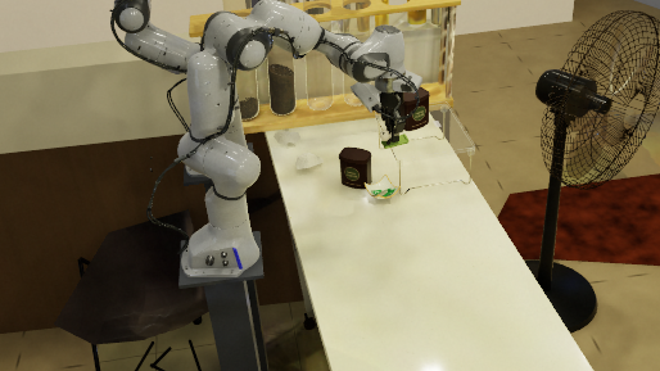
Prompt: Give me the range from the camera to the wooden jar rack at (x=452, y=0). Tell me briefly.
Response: Close to 2.71m.

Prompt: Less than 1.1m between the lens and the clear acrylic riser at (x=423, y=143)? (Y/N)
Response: N

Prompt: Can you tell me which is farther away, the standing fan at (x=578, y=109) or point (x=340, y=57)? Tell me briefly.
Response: Farther: the standing fan at (x=578, y=109)

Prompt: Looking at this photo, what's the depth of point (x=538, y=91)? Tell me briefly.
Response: Maybe 3.00m.

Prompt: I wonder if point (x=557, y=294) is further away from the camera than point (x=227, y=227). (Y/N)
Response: Y

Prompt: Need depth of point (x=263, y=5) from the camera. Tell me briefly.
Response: Maybe 1.96m.

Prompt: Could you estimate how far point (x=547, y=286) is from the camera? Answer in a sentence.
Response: It's roughly 3.51m from the lens.

